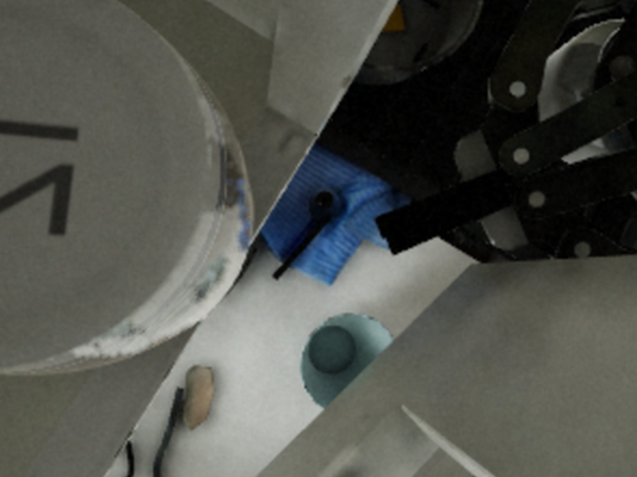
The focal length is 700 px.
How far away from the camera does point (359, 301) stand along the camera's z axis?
75.8 centimetres

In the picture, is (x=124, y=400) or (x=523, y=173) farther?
(x=124, y=400)

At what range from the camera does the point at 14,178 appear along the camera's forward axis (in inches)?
4.82

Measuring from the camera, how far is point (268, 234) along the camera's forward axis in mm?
717

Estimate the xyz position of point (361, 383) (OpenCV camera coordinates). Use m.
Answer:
(0.014, 0.046, 0.227)

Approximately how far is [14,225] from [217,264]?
4.3 centimetres

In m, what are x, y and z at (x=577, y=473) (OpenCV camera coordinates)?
(0.036, 0.032, 0.096)

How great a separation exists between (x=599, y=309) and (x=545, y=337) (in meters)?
0.014

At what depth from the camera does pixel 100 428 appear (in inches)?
9.12

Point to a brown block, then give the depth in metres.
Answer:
(199, 406), 0.727 metres

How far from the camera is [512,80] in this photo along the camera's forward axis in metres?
0.186

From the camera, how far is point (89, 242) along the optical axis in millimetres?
123

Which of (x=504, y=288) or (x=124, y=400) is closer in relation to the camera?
(x=504, y=288)

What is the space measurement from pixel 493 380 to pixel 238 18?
0.154 m

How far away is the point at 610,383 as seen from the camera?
0.108 meters

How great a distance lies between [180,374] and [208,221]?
0.630 meters

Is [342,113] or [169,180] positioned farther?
[342,113]

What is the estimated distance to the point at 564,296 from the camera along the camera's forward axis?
15.2 cm
